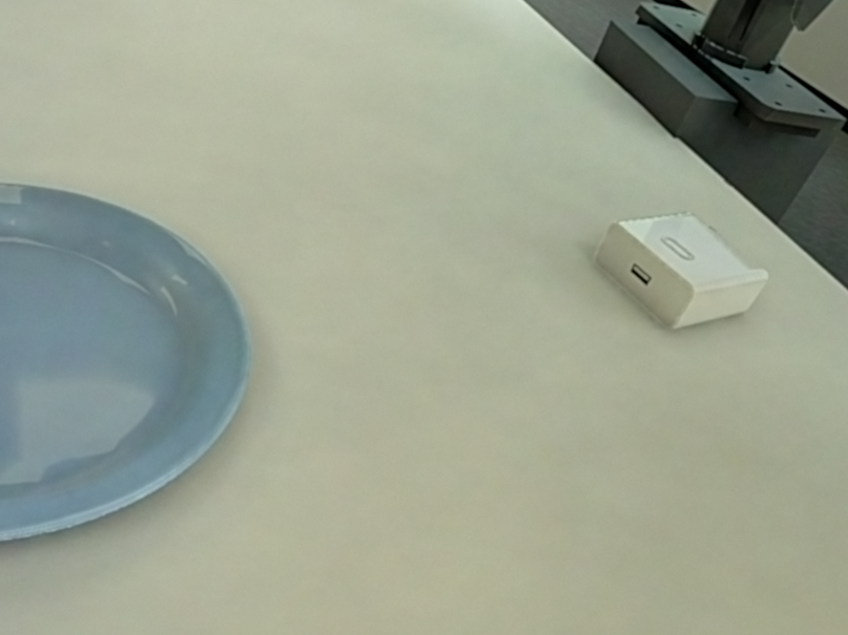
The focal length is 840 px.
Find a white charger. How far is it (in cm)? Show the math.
Pixel: (660, 260)
Endpoints: (618, 221), (733, 313)
Apparent size = sqrt((733 - 618)**2 + (313 - 221)**2) = 147 px
Actual size ~ 7.6 cm
Distance = focal length * actual size / apparent size = 840 * 7.6 / 147 = 43.4 cm
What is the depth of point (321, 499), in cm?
28.0
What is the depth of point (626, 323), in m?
0.408
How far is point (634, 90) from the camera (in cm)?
66.9
